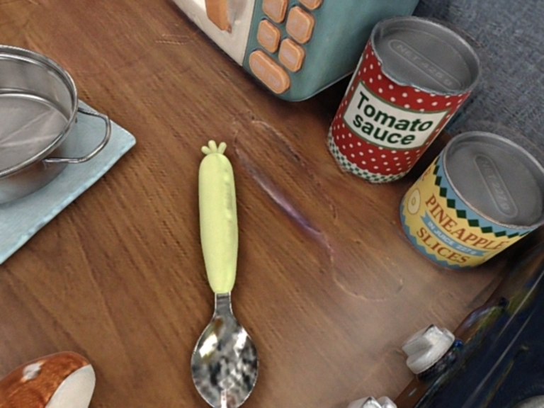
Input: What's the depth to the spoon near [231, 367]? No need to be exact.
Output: 19 cm.
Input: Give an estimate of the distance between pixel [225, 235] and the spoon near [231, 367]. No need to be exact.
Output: 7 cm.
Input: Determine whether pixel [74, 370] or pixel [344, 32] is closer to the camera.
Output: Pixel [74, 370].
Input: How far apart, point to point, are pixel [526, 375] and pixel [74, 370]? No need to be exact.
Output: 19 cm.
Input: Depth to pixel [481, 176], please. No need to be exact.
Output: 23 cm.
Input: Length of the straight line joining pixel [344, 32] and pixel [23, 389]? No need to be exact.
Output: 24 cm.
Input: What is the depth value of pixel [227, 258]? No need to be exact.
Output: 21 cm.
